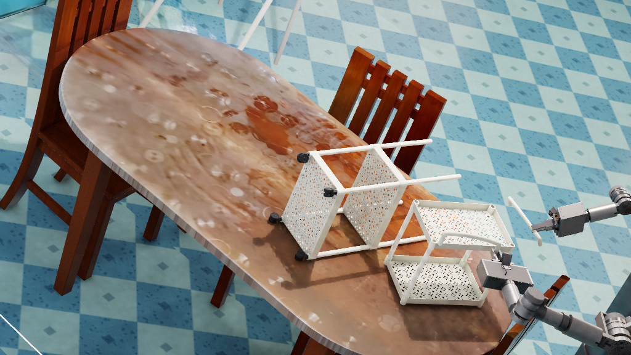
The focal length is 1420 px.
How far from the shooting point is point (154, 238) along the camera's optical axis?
5.66 meters

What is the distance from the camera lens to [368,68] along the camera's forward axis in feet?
17.18

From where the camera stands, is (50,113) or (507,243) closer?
(507,243)

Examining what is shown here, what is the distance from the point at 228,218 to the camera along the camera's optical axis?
461.9 cm

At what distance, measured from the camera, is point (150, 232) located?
5624 millimetres

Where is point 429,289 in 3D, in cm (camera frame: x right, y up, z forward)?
(37.4, -36.8, 466.0)

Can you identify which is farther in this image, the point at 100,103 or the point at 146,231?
the point at 146,231

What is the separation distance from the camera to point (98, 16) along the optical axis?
5.13 metres

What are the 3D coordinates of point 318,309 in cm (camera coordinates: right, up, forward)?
(0.9, -40.9, 442.8)

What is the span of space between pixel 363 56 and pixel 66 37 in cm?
107.3

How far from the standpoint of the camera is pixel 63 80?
489.3 centimetres

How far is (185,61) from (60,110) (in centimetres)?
50.4

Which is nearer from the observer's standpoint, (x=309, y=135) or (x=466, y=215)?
(x=466, y=215)

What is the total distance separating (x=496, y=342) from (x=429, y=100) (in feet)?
3.30

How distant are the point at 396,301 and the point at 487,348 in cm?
32.5

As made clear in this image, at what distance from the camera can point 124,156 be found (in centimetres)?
468.7

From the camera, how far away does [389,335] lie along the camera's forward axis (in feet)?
14.57
